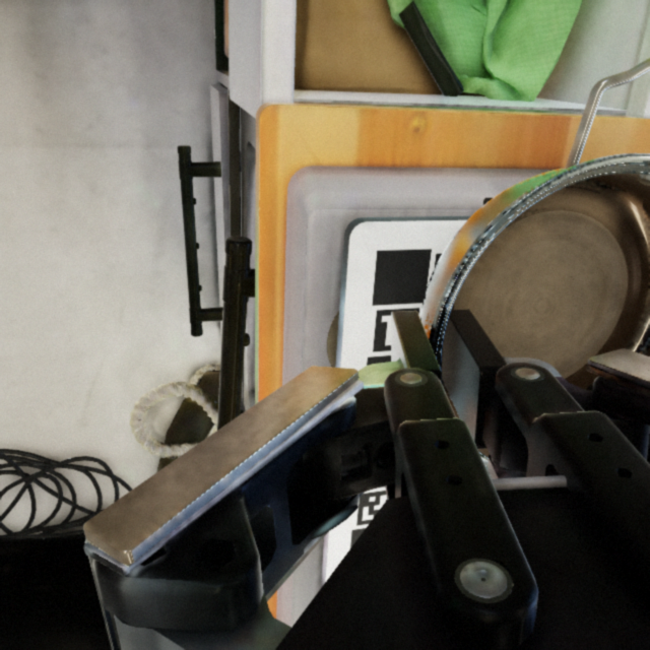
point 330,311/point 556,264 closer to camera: Point 556,264
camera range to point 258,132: 22.9 cm
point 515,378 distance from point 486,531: 5.2 cm
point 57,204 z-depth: 75.6 cm
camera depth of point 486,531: 7.9 cm
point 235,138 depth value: 59.0 cm
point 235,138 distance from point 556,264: 46.2 cm
